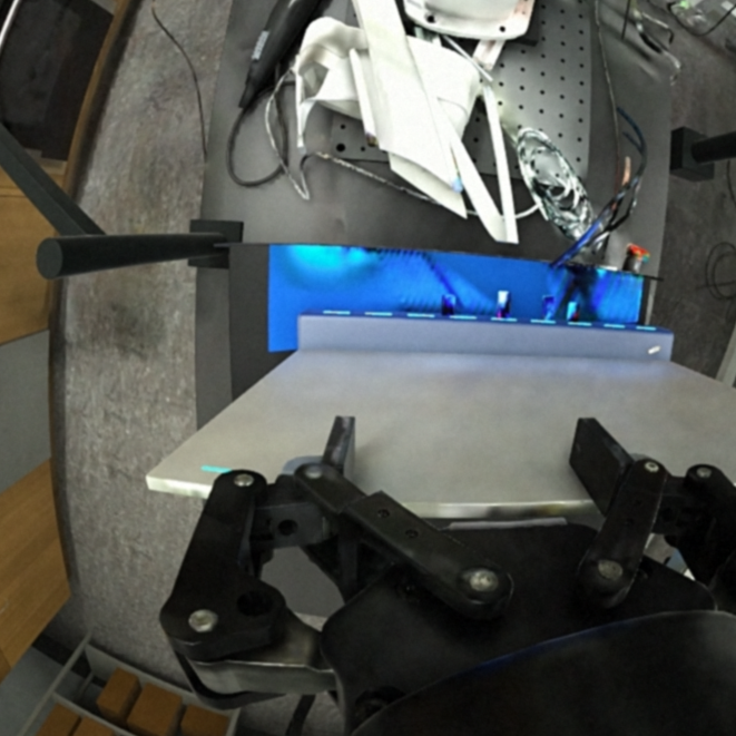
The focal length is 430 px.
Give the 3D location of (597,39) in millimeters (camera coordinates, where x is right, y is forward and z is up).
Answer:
(294, 382, 416)

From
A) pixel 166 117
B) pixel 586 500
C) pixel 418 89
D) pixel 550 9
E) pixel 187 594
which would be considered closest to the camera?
pixel 187 594

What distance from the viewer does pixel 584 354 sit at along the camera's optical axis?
381mm

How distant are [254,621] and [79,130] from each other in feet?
5.46

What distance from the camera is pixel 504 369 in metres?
0.33

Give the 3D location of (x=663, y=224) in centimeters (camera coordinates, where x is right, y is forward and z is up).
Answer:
(38.2, 44.6, 18.2)

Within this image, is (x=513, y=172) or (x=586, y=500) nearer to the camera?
(x=586, y=500)

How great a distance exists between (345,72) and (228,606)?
0.42m

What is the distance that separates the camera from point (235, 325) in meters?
0.44

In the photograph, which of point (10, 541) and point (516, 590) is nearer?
point (516, 590)

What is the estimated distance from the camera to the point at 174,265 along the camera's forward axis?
1258 millimetres

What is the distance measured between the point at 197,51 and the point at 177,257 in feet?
3.86

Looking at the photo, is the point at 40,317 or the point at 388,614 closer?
the point at 388,614

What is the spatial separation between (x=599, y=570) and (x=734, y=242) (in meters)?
1.67

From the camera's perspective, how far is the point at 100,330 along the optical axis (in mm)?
1342

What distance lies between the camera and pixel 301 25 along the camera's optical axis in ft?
1.29

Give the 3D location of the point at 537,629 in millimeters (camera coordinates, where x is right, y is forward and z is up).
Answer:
(30, 64, -48)

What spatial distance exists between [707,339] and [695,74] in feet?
3.09

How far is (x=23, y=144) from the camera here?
81.3 centimetres

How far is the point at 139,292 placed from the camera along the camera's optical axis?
1.29 m

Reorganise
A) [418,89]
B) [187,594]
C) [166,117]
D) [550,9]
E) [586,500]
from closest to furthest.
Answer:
[187,594]
[586,500]
[418,89]
[550,9]
[166,117]

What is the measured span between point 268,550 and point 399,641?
0.06 metres

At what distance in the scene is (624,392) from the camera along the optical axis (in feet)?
0.87
